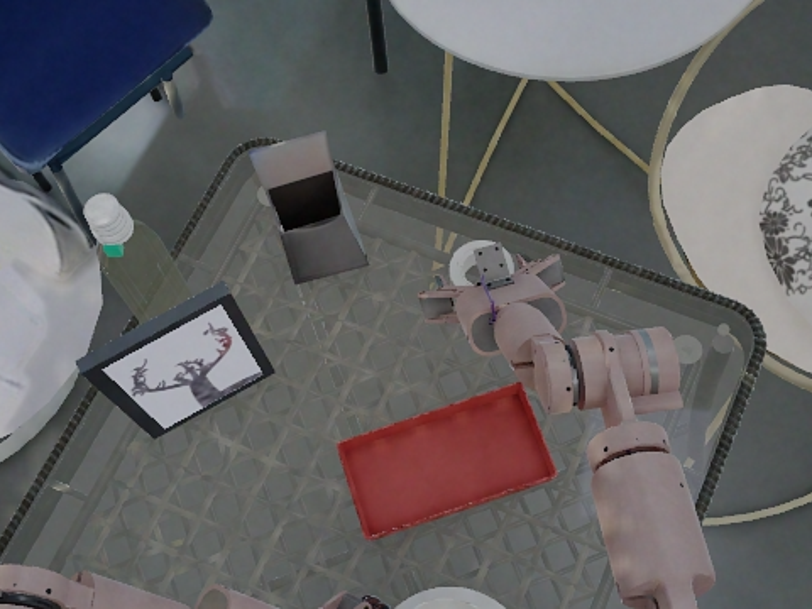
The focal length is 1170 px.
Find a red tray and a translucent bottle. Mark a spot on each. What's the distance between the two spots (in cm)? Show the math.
Red tray: at (406, 459), depth ≈ 117.4 cm
Translucent bottle: at (127, 252), depth ≈ 109.6 cm
Difference across the image ≈ 33.4 cm
Depth difference = 117.4 - 109.6 = 7.8 cm
Straight-line distance = sqrt(difference across the image^2 + depth difference^2) = sqrt(33.4^2 + 7.8^2) = 34.3 cm
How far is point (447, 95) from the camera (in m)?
1.625
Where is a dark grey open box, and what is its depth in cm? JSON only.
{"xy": [301, 190], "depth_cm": 123.2}
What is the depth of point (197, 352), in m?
1.112
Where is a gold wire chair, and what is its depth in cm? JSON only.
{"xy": [657, 200], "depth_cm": 148.0}
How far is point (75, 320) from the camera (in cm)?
170.0
